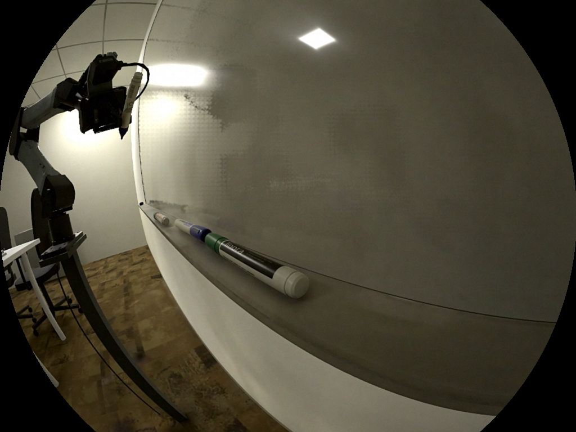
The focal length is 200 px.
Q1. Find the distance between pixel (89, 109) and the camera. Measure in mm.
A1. 175 millimetres

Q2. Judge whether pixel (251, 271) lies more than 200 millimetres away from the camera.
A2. no

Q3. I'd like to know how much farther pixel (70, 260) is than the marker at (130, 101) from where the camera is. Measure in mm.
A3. 59 millimetres

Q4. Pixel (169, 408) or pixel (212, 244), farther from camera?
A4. pixel (169, 408)

